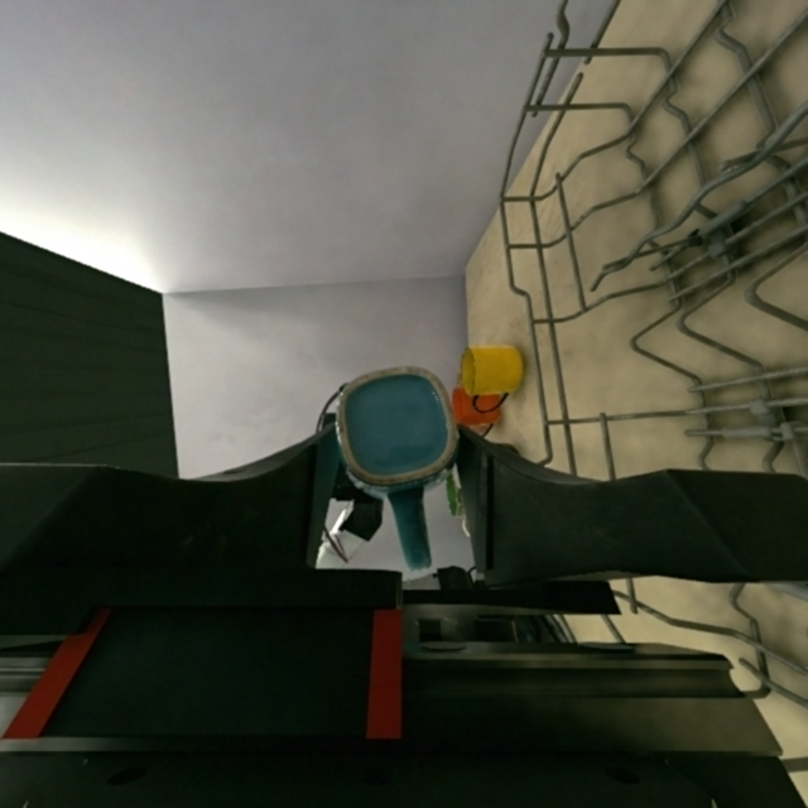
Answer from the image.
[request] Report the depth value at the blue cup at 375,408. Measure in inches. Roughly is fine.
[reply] About 4 in.
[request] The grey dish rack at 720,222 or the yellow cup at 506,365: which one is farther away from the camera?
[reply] The yellow cup.
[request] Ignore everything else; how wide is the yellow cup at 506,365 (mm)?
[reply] About 113 mm.
